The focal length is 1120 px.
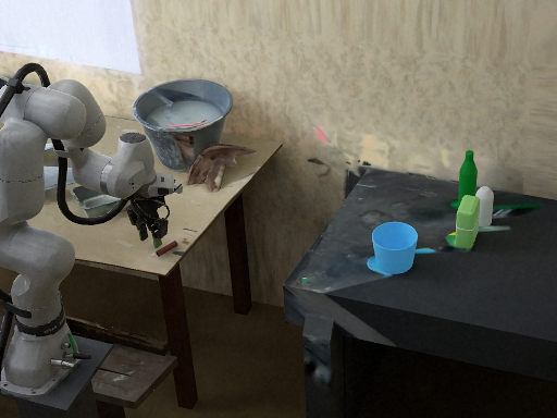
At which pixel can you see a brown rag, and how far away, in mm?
(209, 159), 3382 mm

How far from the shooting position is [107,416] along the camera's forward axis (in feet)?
10.728

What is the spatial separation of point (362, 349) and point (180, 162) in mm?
799

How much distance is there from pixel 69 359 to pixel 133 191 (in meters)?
0.457

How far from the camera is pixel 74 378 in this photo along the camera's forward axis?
2.732 metres

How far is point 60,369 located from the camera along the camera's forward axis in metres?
2.746

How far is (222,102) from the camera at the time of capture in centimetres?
345.0

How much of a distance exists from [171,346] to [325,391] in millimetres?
539

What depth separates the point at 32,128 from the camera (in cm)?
248.2

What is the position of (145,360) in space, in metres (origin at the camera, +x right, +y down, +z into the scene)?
(-0.376, 0.428, 3.163)

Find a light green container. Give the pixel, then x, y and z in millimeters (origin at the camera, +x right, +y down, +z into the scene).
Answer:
(465, 221), at (510, 34, 3064)

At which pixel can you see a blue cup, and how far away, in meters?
(396,236), 3.112 meters

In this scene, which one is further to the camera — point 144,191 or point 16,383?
point 144,191

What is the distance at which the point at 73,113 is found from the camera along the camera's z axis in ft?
8.132

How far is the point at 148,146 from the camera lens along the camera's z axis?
2903 mm

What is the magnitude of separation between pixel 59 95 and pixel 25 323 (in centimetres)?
57.4

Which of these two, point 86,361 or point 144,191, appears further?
point 144,191

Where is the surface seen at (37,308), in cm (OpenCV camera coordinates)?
(-57.0, 23.5, 264.9)

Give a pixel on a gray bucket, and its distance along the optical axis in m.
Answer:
(173, 122), 3.418 m

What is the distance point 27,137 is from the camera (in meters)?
2.465
